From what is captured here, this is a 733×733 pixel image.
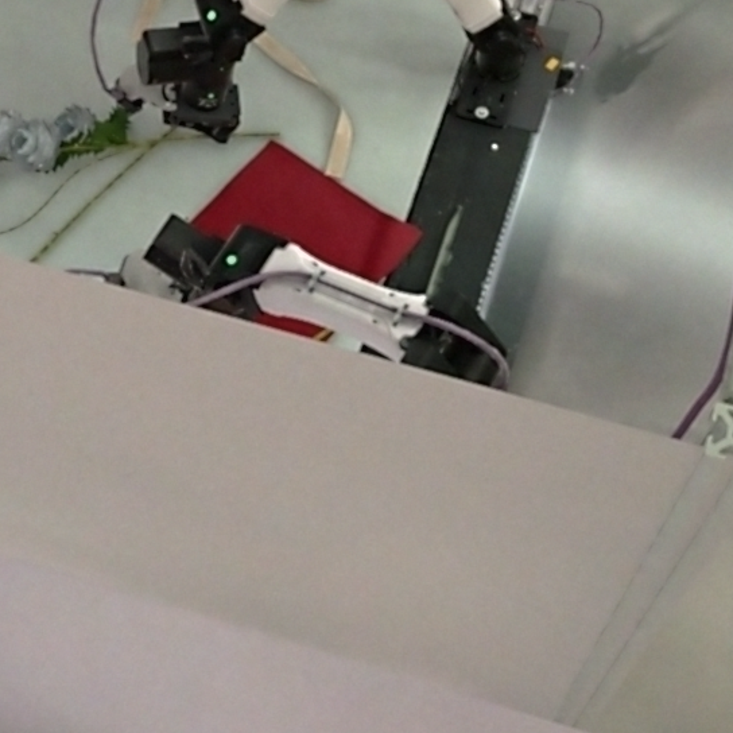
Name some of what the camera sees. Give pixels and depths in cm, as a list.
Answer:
- grey-blue flower [80, 130]: 191.6 cm
- cream ribbon [333, 170]: 195.6 cm

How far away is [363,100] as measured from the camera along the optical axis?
2012 mm

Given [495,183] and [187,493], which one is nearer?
[187,493]

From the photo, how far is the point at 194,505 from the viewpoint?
42.41 inches

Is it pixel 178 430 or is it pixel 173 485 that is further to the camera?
pixel 173 485

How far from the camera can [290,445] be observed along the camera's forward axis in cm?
89.8

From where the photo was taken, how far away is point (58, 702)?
42.93 inches

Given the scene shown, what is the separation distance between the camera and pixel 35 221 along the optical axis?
6.358 feet

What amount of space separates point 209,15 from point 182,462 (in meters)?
0.88

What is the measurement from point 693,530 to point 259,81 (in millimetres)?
1348

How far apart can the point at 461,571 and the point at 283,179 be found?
1.03 metres

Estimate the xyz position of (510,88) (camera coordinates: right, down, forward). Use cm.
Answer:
(19.9, -38.7, 199.8)

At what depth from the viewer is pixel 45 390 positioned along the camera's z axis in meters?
0.94

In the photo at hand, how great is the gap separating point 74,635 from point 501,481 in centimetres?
26.3

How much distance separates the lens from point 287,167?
1.96 m

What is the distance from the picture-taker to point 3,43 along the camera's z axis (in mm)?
2066

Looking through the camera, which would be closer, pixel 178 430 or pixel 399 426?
pixel 399 426

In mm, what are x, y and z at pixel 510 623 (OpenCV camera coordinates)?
(109, 195, 1099)
